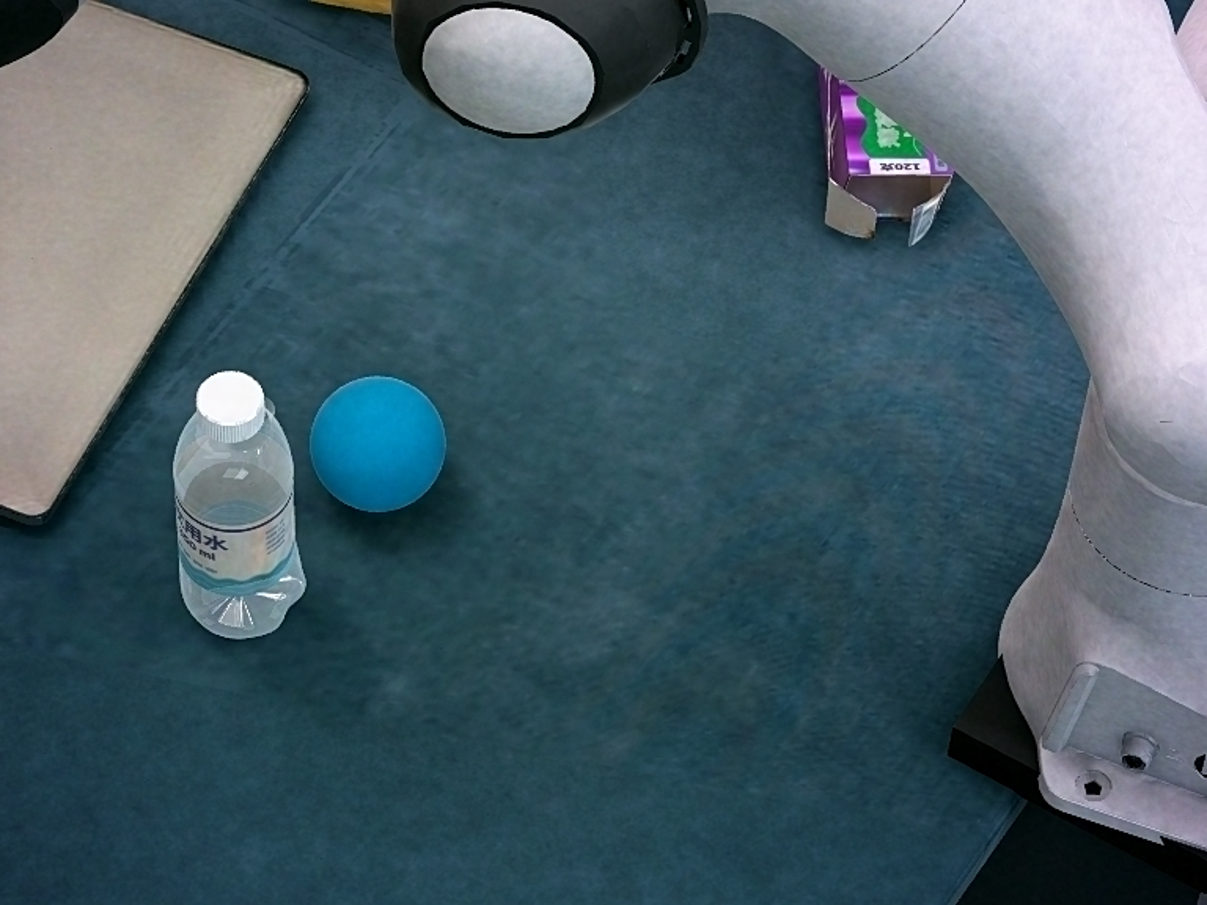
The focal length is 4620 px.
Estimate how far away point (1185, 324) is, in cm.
180.8
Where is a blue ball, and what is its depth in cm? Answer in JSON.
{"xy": [381, 432], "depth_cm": 217.9}
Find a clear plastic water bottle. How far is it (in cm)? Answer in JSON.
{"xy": [252, 498], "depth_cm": 208.9}
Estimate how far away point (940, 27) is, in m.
1.774
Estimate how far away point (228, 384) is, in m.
2.068
